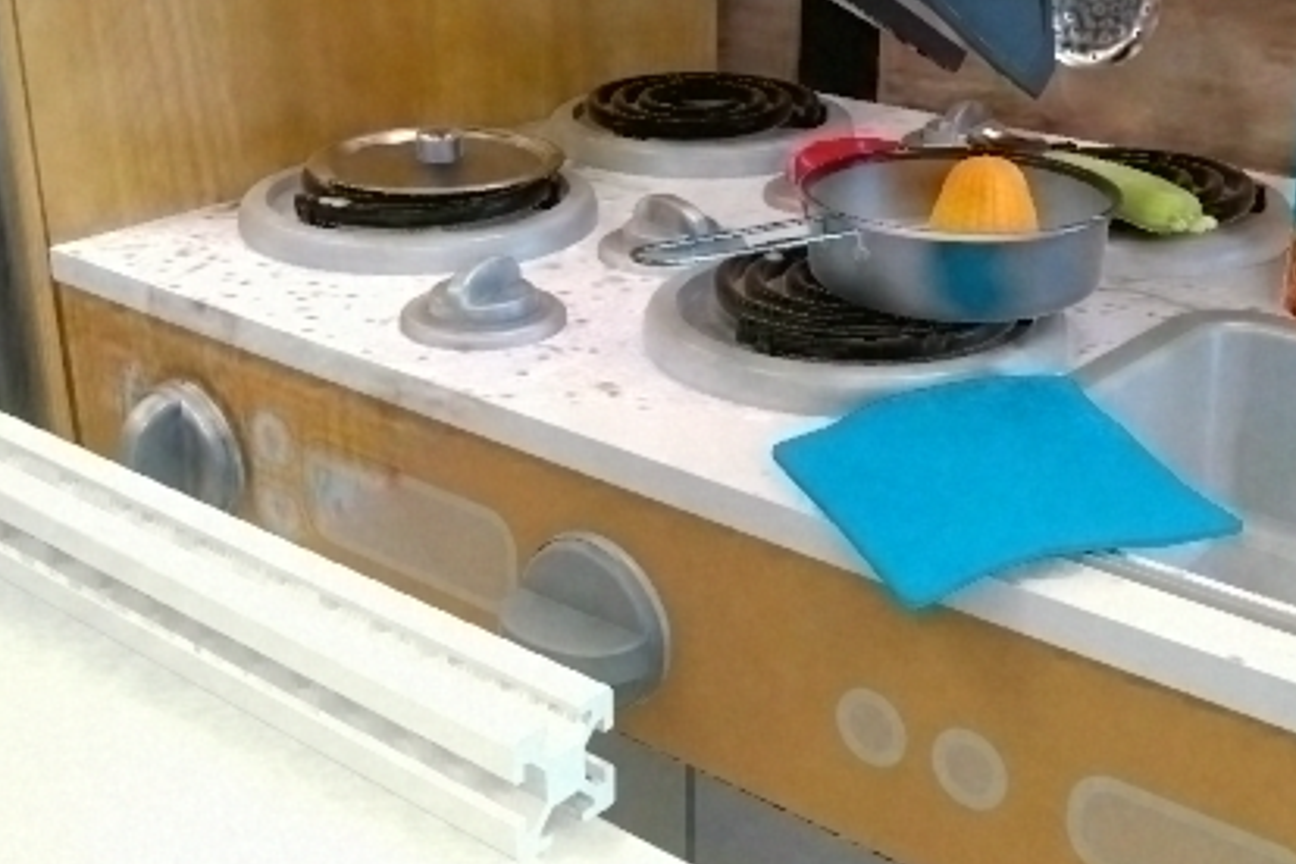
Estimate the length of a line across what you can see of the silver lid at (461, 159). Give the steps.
True size ~ 9.7 cm
Opposite edges: (310, 159), (566, 159)
Size in the image = 566 - 310 = 256 px
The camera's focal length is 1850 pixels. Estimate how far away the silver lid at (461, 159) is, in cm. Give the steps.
Depth = focal length * true size / size in the image = 1850 * 9.7 / 256 = 70.1 cm
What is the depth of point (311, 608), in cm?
29.6
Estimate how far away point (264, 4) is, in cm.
71.9
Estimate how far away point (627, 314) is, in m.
0.61
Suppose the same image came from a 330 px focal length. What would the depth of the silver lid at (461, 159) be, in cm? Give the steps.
Depth = focal length * true size / size in the image = 330 * 9.7 / 256 = 12.5 cm
